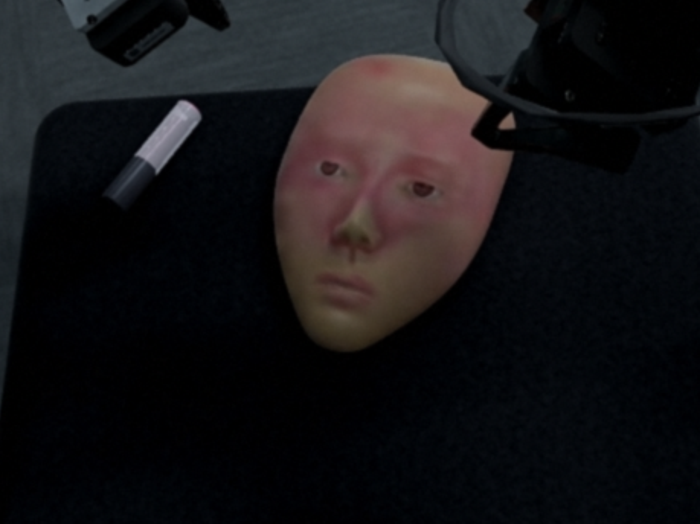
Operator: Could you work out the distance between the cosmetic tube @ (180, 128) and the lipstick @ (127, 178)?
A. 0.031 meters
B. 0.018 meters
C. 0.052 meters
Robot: C
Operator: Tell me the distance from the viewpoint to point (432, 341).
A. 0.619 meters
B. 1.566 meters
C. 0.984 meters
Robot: A
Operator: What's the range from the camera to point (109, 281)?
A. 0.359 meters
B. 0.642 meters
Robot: B
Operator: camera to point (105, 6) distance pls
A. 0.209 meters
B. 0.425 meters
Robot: B
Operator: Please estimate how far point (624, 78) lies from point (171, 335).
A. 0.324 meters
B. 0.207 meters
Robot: A
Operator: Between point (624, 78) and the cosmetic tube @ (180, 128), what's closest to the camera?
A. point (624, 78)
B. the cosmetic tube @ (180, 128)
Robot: A
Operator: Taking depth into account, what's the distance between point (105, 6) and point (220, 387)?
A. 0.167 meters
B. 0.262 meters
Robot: B
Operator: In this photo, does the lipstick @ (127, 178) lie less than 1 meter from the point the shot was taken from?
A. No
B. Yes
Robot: B
